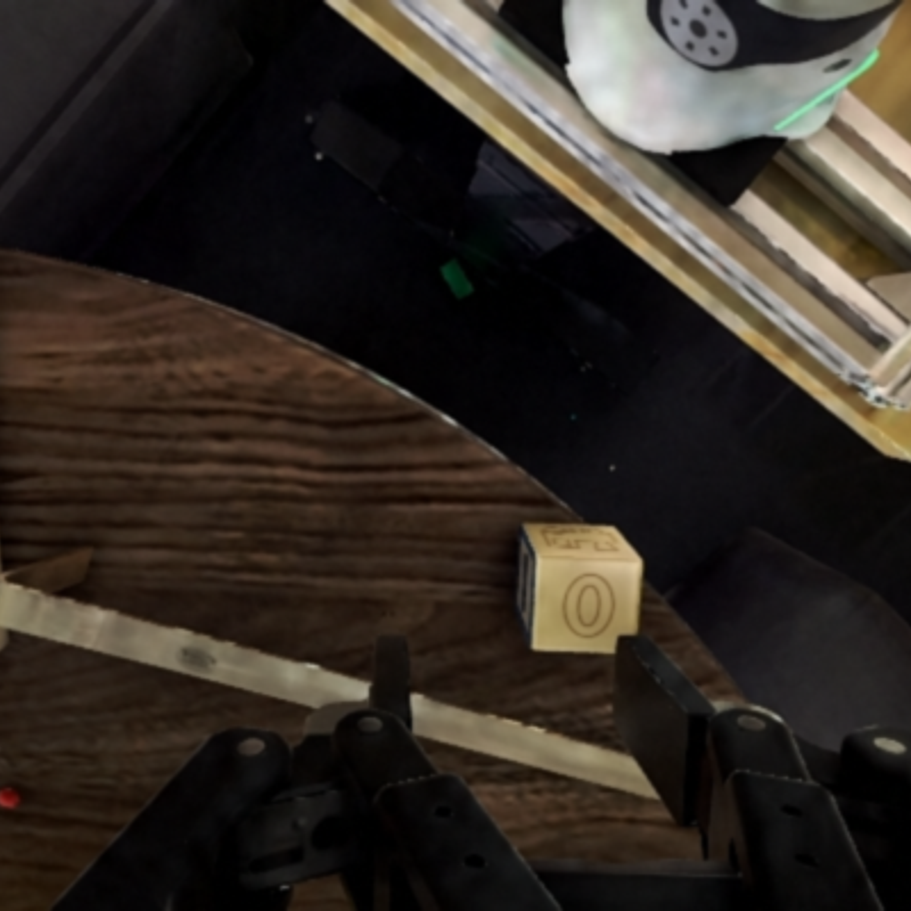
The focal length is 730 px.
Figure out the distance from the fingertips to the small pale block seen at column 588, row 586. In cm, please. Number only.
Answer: 5.4
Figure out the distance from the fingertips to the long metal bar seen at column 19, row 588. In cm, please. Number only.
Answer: 13.0
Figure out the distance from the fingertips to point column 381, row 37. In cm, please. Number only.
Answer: 43.0
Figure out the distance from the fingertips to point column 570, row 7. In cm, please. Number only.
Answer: 37.2
